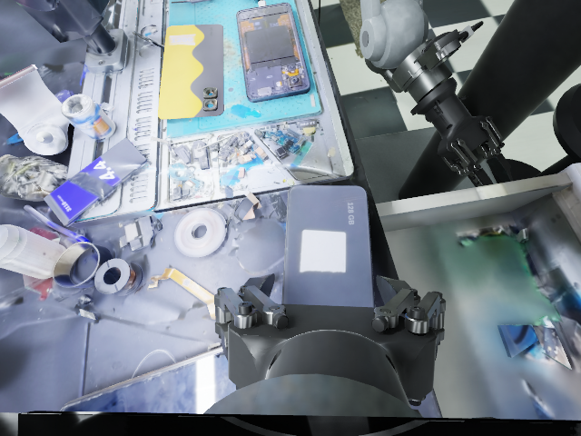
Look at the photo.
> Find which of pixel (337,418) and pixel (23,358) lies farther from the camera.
pixel (23,358)
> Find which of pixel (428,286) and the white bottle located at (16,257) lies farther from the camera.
pixel (428,286)
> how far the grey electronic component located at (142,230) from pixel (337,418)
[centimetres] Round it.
32 cm
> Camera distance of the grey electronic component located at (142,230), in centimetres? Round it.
29 cm
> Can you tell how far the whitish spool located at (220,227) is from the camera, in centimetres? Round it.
28 cm
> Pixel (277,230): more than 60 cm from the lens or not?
no
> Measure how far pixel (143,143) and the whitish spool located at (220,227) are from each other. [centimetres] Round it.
14 cm
